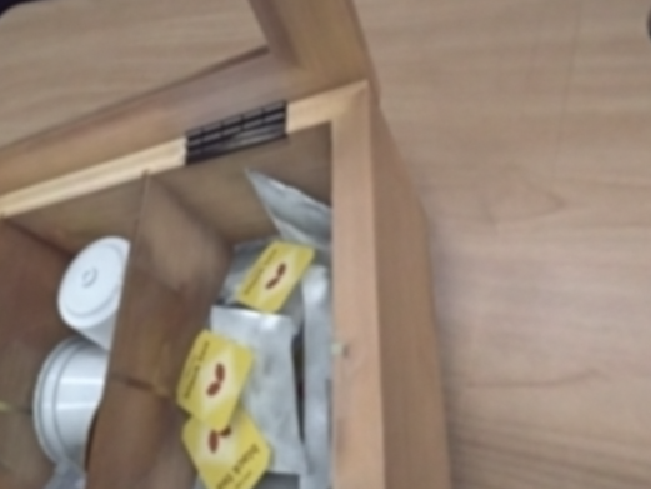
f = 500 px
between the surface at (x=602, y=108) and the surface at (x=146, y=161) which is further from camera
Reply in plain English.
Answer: When the surface at (x=602, y=108) and the surface at (x=146, y=161) are compared by camera distance, the farther is the surface at (x=602, y=108).
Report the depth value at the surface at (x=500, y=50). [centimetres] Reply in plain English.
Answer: The distance from the camera to the surface at (x=500, y=50) is 23.8 centimetres.
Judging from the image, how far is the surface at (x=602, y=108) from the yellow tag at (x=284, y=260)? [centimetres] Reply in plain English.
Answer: The surface at (x=602, y=108) and the yellow tag at (x=284, y=260) sit about 14.2 centimetres from each other.
